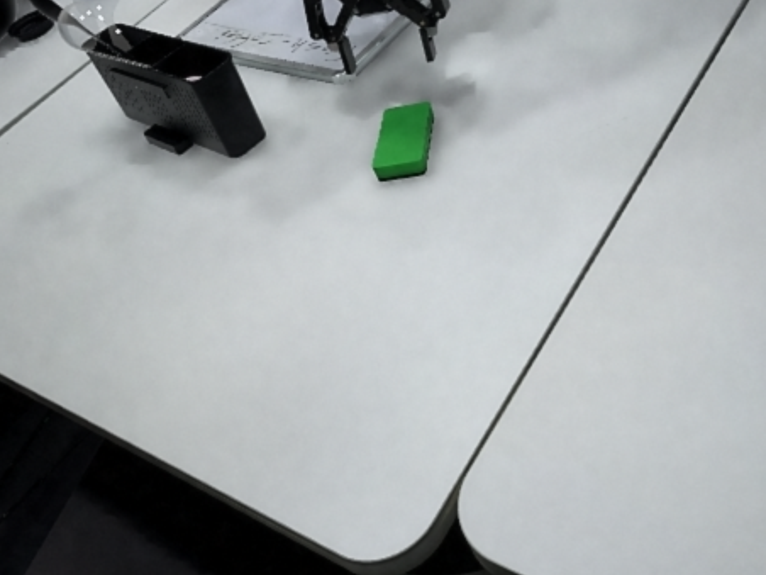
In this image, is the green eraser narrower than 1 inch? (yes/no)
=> No.
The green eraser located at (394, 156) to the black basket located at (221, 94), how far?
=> ~8.7 inches.
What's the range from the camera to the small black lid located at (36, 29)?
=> ~56.2 inches.
